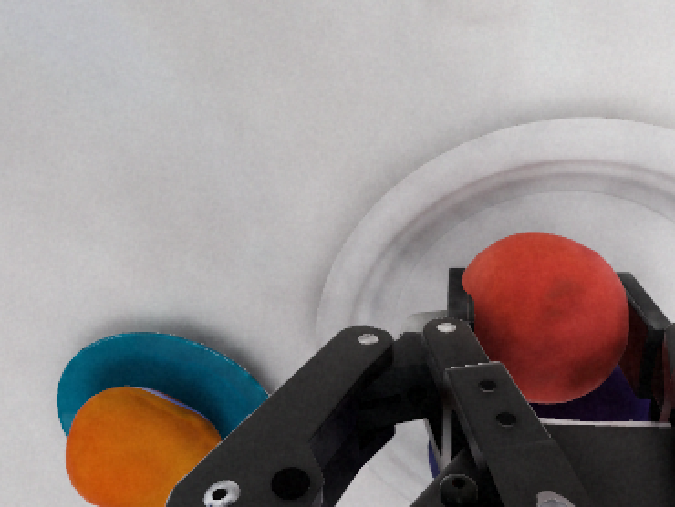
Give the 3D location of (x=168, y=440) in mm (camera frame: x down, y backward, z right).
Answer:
(69, -206, -58)

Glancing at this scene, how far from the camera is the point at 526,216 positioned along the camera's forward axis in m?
0.17

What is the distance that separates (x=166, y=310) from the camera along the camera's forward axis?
0.23m

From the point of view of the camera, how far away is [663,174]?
0.14m

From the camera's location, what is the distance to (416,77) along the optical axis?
0.17 meters

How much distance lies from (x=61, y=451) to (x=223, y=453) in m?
0.22

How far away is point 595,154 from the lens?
0.14 meters

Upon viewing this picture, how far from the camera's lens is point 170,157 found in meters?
0.20

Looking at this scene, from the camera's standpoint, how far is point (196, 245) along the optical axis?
21.1cm

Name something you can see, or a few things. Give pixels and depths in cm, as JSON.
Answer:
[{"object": "red toy fruit", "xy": [551, 323], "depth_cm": 12.0}]

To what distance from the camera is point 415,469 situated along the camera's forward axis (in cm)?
20.9

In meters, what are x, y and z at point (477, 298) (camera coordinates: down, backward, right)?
(0.012, -0.136, 0.040)

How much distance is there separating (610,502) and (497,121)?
12.4cm

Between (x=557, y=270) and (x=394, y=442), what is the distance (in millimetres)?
113
